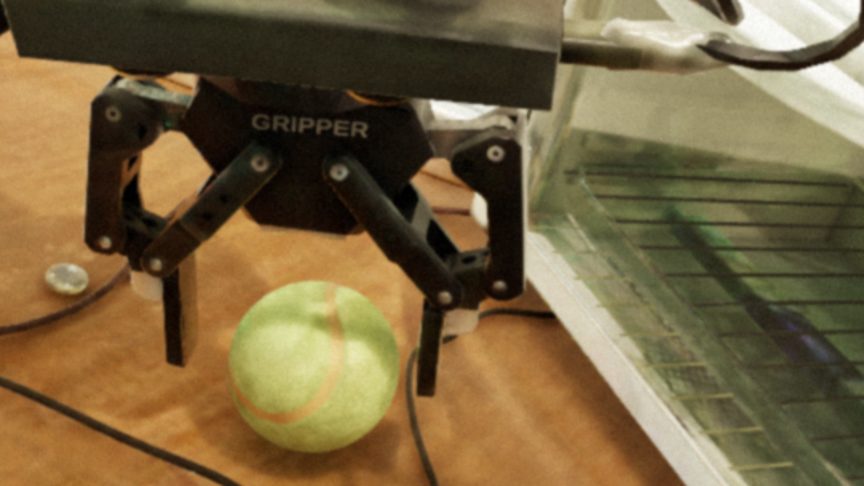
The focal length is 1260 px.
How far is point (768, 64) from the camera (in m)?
0.30
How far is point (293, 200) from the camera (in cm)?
41.8
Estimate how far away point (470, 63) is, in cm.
29.4
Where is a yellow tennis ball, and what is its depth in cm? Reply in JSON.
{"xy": [339, 378], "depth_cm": 44.1}
